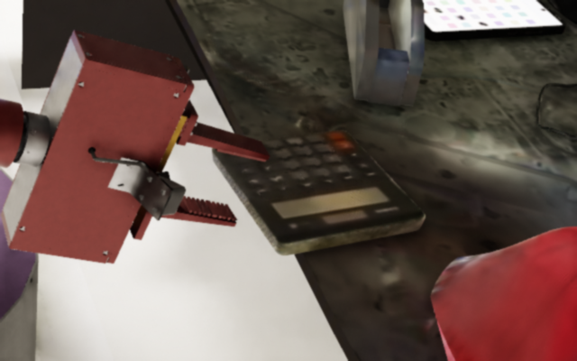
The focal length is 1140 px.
point column 36, row 245 camera distance ... 83 cm.
the tape dispenser at column 374, row 53 camera distance ... 103 cm.
point column 380, row 42 camera distance ... 111 cm.
